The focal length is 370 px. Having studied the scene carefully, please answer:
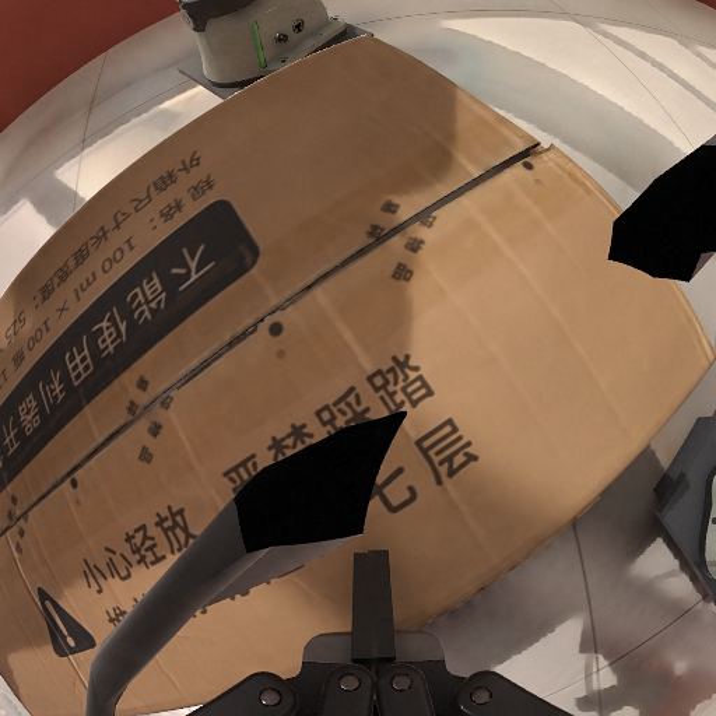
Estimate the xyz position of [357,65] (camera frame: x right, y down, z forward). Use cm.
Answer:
(0.0, -16.9, 16.7)

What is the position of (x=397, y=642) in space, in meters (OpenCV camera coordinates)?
(0.010, 0.074, 0.076)

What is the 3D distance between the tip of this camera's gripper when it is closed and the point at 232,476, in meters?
0.066

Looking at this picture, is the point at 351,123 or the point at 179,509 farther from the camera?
the point at 351,123

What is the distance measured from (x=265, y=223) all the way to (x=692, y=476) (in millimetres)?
452

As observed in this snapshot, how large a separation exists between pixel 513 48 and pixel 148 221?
2.507ft

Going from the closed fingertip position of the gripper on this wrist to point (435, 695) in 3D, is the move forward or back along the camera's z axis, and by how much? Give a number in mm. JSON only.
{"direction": "back", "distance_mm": 48}

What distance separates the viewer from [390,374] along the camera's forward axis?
0.454ft

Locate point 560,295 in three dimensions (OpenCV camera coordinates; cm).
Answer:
(8.2, -2.5, 13.4)

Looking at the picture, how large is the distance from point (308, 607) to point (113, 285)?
17.7 cm

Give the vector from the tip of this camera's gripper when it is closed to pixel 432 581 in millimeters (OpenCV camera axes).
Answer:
(24, 15, 13)

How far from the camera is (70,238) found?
0.166m

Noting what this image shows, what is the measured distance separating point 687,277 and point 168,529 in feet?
0.583

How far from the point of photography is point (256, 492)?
2.0cm

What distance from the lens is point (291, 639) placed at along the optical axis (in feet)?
0.398

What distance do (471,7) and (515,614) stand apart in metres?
1.125

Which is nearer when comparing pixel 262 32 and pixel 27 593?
pixel 27 593

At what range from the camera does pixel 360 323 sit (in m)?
0.142

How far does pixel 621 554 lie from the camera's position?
345 mm

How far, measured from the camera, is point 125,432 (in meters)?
0.146

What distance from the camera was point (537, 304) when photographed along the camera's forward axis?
134mm

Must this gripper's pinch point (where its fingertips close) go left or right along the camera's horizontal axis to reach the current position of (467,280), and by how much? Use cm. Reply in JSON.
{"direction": "right", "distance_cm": 3.9}

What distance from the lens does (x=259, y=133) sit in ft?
0.546

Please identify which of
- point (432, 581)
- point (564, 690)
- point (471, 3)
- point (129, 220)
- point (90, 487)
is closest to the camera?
point (432, 581)

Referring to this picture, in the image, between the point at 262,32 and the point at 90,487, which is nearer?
the point at 90,487

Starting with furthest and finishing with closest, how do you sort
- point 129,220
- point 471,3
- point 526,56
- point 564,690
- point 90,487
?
point 471,3
point 526,56
point 564,690
point 129,220
point 90,487

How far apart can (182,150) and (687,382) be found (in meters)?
0.284
